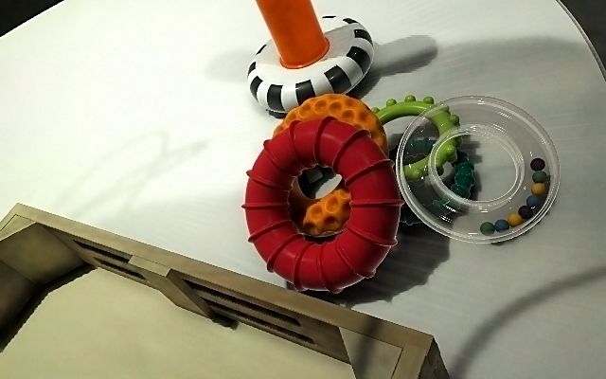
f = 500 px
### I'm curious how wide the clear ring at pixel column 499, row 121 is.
8.1 centimeters.

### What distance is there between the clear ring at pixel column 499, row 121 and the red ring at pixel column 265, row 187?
13.1 centimeters.

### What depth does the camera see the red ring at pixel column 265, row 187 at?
27.8 centimeters.

